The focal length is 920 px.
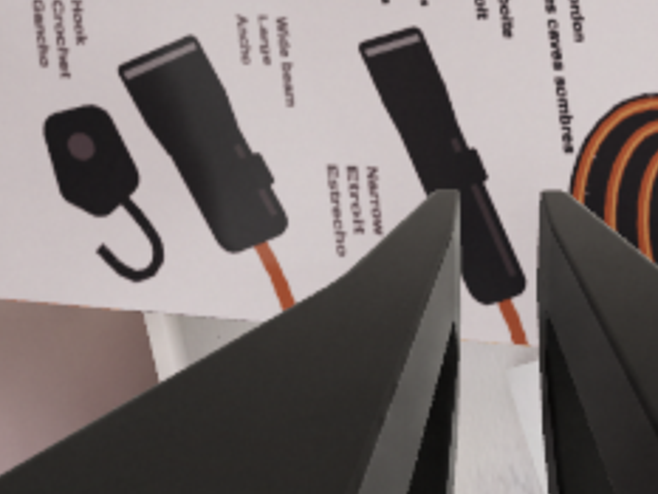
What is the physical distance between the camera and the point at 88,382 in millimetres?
1102

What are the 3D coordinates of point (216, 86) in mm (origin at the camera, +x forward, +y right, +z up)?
(144, -17, 25)

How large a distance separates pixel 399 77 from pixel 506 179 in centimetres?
2.3

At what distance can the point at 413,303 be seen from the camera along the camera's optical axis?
0.064 meters

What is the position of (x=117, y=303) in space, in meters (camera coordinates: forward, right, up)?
(0.150, -0.031, -0.008)

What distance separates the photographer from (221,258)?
14.6 cm

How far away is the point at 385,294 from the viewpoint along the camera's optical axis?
6.6 cm

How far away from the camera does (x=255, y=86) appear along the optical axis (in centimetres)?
14.3

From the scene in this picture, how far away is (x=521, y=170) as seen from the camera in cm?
13.7

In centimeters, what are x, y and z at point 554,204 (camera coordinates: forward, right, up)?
(9.1, 2.3, 0.4)

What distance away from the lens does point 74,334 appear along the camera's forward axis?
1099mm

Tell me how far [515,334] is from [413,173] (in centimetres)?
2.9

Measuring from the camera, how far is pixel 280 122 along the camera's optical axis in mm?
142

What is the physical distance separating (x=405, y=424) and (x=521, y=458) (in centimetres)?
26.3

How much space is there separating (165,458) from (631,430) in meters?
0.024

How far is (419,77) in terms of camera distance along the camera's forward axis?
0.138 metres

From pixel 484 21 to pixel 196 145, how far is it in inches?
1.89
